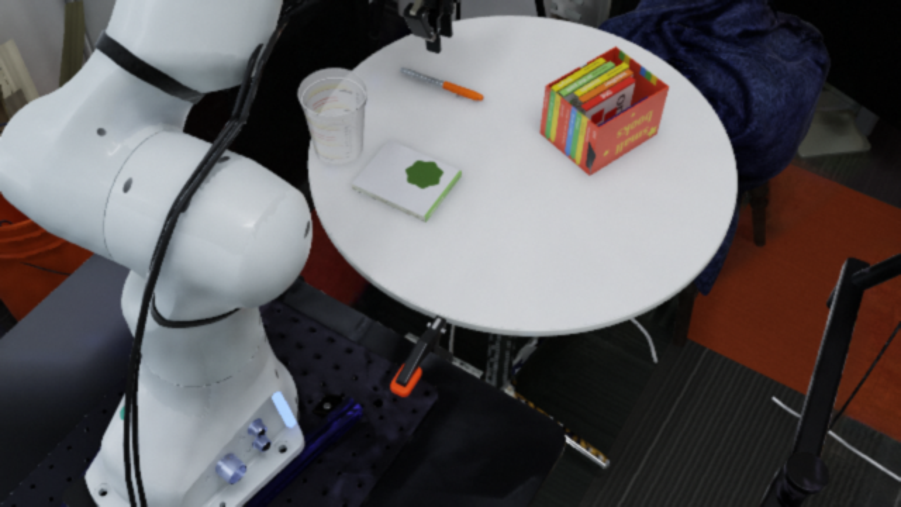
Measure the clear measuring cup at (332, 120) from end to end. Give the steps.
True size ≈ 13.4 cm
Edges: (332, 67), (332, 165)
Apparent size = 165 - 67 = 98 px
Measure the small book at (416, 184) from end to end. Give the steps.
True size ≈ 12.1 cm
Edges: (368, 162), (444, 197)
Apparent size = sqrt((444 - 368)^2 + (197 - 162)^2) = 84 px
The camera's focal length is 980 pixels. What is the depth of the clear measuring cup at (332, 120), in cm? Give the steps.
Distance = focal length * true size / apparent size = 980 * 13.4 / 98 = 134.0 cm
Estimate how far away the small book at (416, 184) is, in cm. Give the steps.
Distance = focal length * true size / apparent size = 980 * 12.1 / 84 = 141.2 cm
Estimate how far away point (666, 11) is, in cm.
170.1
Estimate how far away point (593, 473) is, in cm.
186.9
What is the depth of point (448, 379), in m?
1.089
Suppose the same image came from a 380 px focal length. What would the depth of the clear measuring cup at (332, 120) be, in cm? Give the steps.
Distance = focal length * true size / apparent size = 380 * 13.4 / 98 = 52.0 cm
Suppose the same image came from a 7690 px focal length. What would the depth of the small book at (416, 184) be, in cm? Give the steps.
Distance = focal length * true size / apparent size = 7690 * 12.1 / 84 = 1107.7 cm
